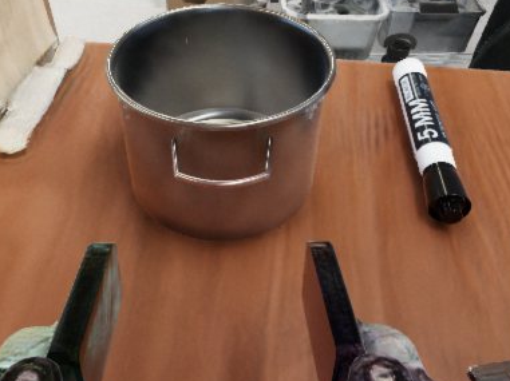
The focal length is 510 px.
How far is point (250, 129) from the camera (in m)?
0.18
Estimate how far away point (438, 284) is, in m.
0.21
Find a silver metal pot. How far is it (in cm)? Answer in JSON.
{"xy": [252, 142], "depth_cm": 18.5}
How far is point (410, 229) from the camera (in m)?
0.23
